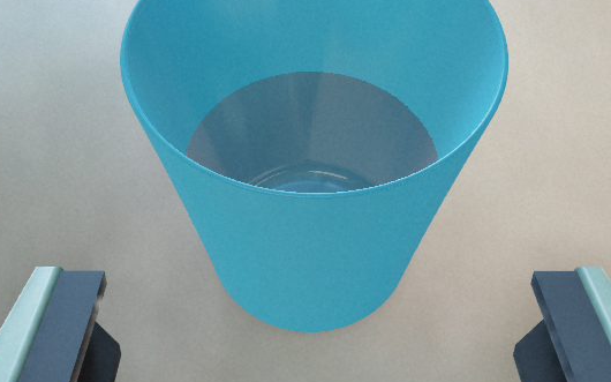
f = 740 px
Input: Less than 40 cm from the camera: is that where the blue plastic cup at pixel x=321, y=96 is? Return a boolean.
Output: True
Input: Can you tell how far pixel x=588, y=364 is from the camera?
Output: About 11.2 cm.
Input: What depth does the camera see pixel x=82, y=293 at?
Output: Depth: 12.4 cm.
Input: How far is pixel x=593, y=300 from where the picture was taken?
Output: Pixel x=593, y=300 sits about 12.3 cm away.
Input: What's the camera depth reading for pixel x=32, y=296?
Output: Roughly 12.2 cm.
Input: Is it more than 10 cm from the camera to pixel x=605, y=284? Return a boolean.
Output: True
